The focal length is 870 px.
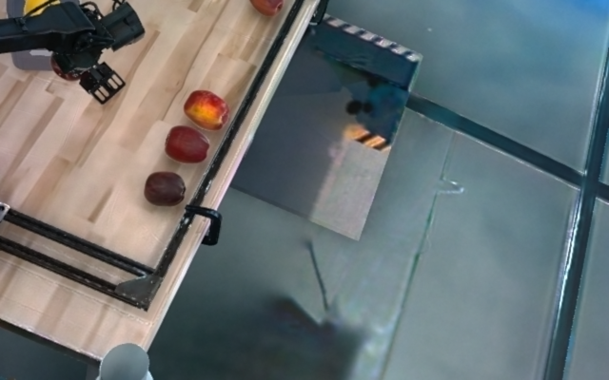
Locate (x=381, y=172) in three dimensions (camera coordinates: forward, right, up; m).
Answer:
(2.903, 0.256, 0.059)

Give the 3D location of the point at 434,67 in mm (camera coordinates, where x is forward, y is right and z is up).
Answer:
(3245, 484, 456)

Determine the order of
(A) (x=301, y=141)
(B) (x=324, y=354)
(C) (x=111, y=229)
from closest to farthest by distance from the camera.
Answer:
(C) (x=111, y=229)
(B) (x=324, y=354)
(A) (x=301, y=141)

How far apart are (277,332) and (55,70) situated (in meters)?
1.174

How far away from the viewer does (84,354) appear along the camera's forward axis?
1450 mm

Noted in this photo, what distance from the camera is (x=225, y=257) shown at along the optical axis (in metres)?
2.581

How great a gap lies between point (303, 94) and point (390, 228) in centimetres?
57.2

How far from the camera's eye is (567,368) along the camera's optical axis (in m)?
2.667

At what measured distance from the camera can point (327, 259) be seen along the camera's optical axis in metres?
2.666

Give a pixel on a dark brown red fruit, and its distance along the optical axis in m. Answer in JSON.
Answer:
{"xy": [159, 193], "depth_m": 1.591}

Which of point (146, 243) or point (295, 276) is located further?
point (295, 276)

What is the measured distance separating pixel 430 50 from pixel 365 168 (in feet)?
2.186

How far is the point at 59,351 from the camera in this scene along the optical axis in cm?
147.3

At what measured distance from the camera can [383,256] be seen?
272.4 centimetres

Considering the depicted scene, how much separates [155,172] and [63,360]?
0.901 meters

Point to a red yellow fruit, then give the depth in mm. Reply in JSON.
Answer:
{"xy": [216, 112], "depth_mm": 1709}

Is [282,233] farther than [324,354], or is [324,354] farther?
[282,233]

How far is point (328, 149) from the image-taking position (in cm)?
289.3

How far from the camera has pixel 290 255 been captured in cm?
264.3
